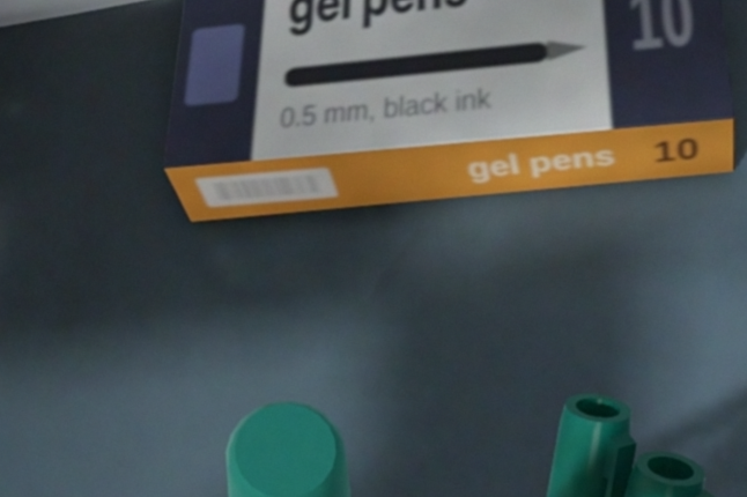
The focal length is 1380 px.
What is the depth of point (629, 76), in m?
0.37
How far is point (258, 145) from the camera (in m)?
0.40
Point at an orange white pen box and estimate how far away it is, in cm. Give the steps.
Pixel: (603, 20)
Opposite edges: (170, 110), (725, 42)
Span in the image = sqrt((725 - 170)^2 + (110 - 42)^2) = 559 px
Actual span: about 15.9 cm
Distance from the camera = focal length * actual span / span in the image = 1380 * 15.9 / 559 = 39.3 cm
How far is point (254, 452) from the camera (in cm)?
9.5
